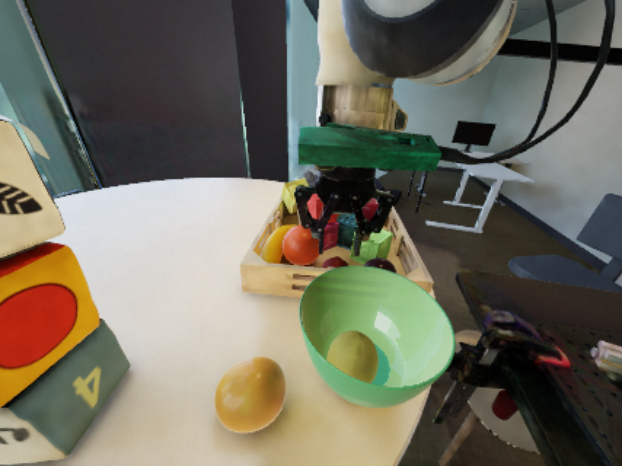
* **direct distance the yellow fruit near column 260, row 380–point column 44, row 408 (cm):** 15.0
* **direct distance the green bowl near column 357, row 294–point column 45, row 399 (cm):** 28.9
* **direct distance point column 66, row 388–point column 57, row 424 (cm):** 2.5
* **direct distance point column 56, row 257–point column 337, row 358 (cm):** 23.7
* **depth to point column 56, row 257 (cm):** 18.1
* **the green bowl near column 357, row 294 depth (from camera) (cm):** 31.8
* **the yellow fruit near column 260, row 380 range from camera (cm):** 20.9
